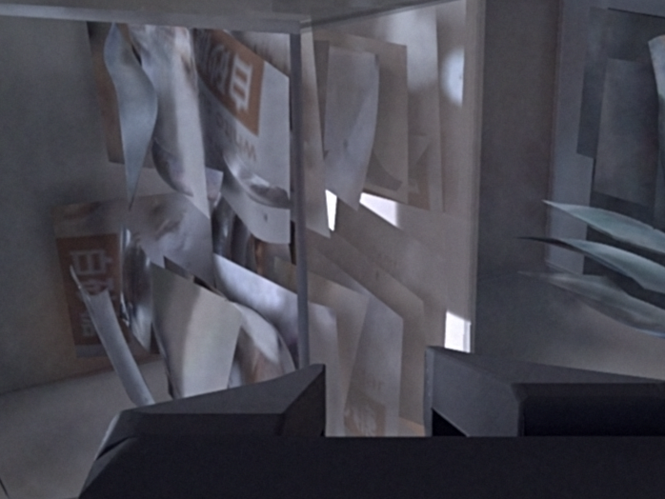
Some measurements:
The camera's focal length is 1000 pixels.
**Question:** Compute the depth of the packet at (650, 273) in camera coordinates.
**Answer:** 308 millimeters

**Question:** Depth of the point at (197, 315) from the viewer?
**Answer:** 253 millimeters

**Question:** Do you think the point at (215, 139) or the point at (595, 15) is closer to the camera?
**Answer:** the point at (215, 139)

